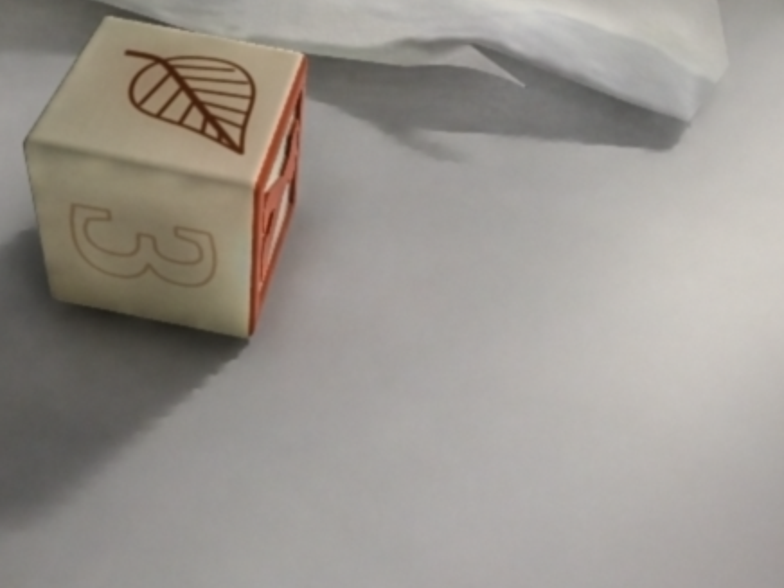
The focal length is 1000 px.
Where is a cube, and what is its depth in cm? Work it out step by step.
Pixel: (164, 229)
Edges: (131, 314), (188, 30)
Apparent size = √((188 − 131)² + (314 − 30)²) = 290 px
Actual size ≈ 4.1 cm
Distance = focal length × actual size ÷ apparent size = 1000 × 4.1 ÷ 290 = 14.1 cm
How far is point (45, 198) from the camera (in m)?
0.130
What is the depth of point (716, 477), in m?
0.137
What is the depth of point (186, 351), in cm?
14.3
